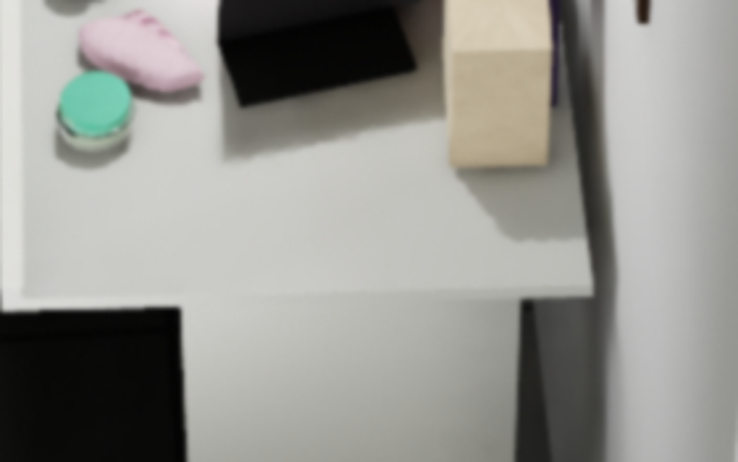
In this picture, how far from the camera is the light beige box at pixel 500,64? Reply in plain English.
Answer:
In camera coordinates, the light beige box at pixel 500,64 has a depth of 4.34m.
Let me know the depth of the black welcome sign at pixel 287,27. Reply in plain English.
Answer:
The distance between the lens and the black welcome sign at pixel 287,27 is 4.54m.
What distance separates the spot at pixel 300,316 from the camera? Reply in plain English.
Answer:
The distance between the lens and the spot at pixel 300,316 is 4.37m.
If I'm looking through this camera, how far away is the spot at pixel 151,66? Reply in plain English.
Answer:
The z-distance from the camera to the spot at pixel 151,66 is 4.48m.
Distance, the spot at pixel 208,347 to the light beige box at pixel 500,64? Reply in plain English.
Answer:
A straight line from the spot at pixel 208,347 to the light beige box at pixel 500,64 would be 0.36m long.
Is the spot at pixel 455,442 less than 7m out from the lens? Reply YES or NO.
Answer:
YES
